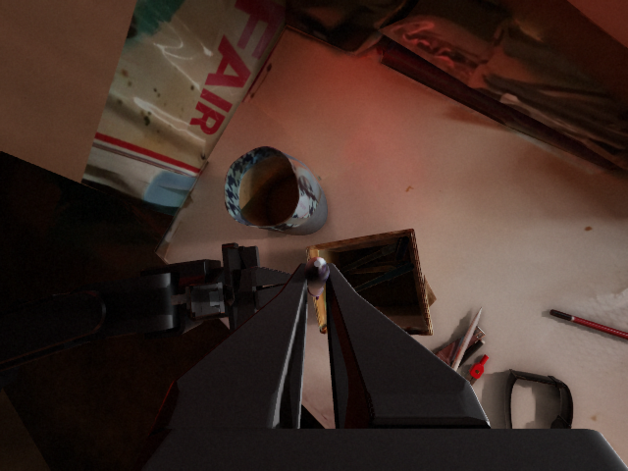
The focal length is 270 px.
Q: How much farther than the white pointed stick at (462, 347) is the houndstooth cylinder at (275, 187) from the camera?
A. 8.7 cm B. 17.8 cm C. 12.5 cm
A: C. 12.5 cm
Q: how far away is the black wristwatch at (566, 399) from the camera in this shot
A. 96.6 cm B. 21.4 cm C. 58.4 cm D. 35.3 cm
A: D. 35.3 cm
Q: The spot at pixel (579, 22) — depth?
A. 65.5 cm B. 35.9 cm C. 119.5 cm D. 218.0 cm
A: B. 35.9 cm
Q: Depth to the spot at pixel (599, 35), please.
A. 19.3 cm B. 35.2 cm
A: B. 35.2 cm
